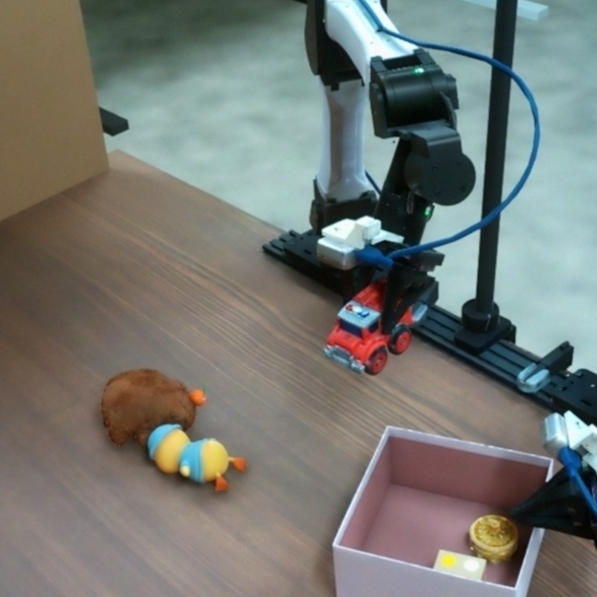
more distant of the point at (450, 271) / the brown plush toy @ (125, 404): The point at (450, 271).
estimated depth of the red toy fire truck @ (360, 335): 1.22 m.
viewer distance to the point at (428, 162): 1.12 m.
the point at (183, 557) depth (from camera): 1.28 m.
viewer distance to the point at (18, 125): 1.87 m.
